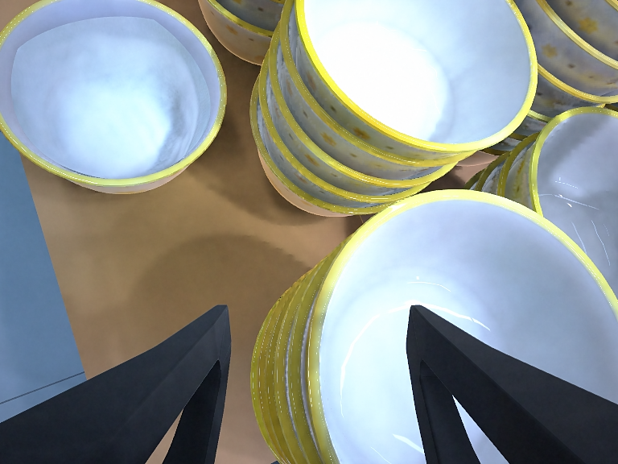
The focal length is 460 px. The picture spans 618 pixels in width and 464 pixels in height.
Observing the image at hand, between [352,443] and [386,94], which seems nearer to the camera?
[352,443]

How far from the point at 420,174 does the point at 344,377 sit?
12.1 cm

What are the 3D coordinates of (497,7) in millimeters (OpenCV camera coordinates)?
(95, -113, 232)

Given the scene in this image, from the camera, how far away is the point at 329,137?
211 mm

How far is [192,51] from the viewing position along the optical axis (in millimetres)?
279

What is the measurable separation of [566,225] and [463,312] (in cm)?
13.7

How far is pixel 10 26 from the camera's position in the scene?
24.0 centimetres

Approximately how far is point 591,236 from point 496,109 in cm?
12.6

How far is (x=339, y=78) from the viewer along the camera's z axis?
0.254m

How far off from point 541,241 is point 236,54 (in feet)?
0.804

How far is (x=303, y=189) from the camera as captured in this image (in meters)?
0.270

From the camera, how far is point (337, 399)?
17.9 centimetres

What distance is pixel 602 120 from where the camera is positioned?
25.6cm

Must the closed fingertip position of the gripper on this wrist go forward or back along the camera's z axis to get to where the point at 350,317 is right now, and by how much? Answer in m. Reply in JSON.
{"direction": "forward", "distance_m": 0.070}

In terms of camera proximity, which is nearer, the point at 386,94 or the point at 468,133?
the point at 468,133

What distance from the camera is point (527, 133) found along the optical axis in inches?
11.55

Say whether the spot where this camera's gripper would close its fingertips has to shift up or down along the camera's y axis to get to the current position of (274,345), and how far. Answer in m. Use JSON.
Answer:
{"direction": "down", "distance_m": 0.022}

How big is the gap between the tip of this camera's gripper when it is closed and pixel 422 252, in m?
0.083

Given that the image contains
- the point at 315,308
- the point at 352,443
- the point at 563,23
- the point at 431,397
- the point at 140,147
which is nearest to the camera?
the point at 431,397

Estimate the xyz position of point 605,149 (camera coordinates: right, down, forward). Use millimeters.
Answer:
(175, -49, 272)

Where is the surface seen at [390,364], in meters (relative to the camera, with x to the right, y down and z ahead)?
(0.034, 0.055, 0.193)

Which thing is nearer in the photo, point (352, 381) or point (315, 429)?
point (315, 429)

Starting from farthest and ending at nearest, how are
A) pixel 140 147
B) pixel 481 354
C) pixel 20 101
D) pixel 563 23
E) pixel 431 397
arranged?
pixel 140 147, pixel 20 101, pixel 563 23, pixel 431 397, pixel 481 354

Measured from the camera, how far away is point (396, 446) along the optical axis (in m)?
0.182

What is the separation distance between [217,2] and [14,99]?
0.430ft

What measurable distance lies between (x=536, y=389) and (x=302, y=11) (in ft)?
0.561

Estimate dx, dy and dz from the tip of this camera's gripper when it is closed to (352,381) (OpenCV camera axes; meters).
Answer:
(0.015, 0.036, 0.064)
